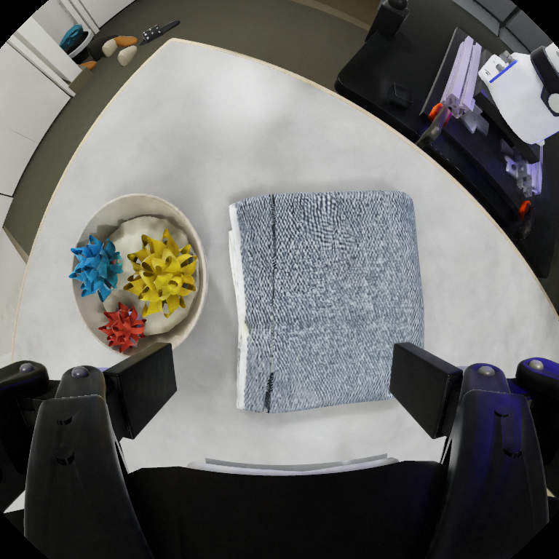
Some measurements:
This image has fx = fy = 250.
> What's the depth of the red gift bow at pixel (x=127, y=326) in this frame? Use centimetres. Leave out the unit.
19.2
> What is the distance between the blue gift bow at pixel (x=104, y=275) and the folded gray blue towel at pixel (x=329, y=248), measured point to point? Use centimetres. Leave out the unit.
21.3
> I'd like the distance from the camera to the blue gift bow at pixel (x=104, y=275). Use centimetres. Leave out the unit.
18.2
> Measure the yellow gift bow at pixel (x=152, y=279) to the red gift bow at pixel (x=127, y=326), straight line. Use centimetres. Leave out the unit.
5.3
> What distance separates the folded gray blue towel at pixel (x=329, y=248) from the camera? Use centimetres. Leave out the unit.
24.1
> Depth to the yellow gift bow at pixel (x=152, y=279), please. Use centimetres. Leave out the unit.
18.6
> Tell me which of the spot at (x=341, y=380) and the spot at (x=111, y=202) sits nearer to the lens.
spot at (x=111, y=202)
